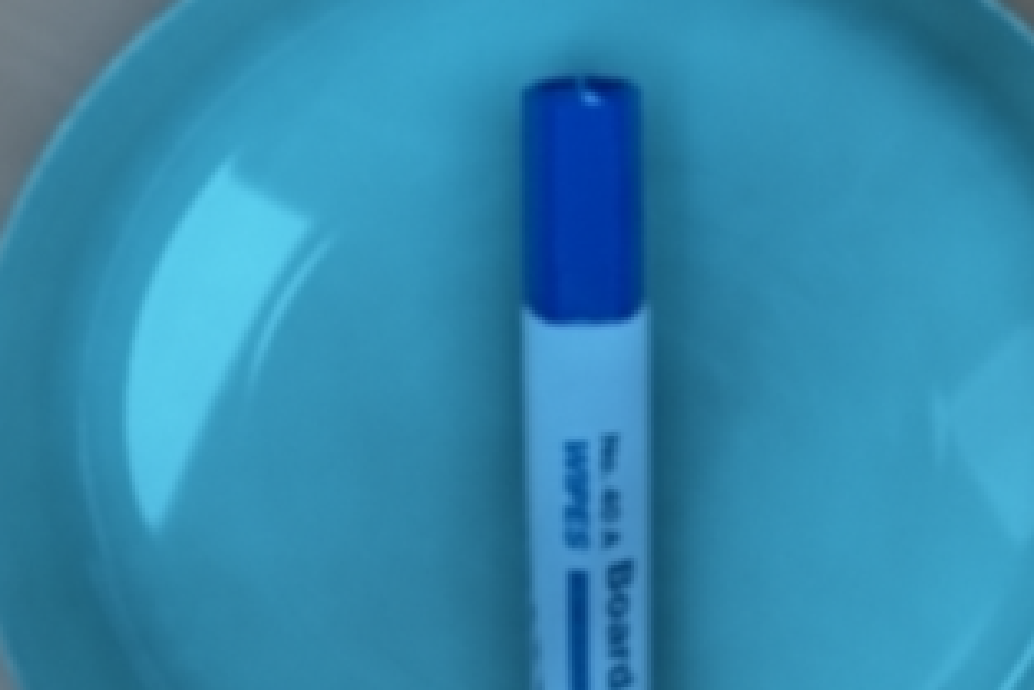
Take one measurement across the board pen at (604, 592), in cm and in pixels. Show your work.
Physical size ≈ 1.8 cm
Endpoints: (528, 592), (650, 592)
Size in the image = 650 - 528 = 122 px
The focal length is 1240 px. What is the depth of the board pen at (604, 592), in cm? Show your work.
Distance = focal length × physical size / size in the image = 1240 × 1.8 / 122 = 18.3 cm
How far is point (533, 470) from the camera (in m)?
0.18
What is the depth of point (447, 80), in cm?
17.7
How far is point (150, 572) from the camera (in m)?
0.20
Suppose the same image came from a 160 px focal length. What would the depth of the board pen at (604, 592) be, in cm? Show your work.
Distance = focal length × physical size / size in the image = 160 × 1.8 / 122 = 2.4 cm
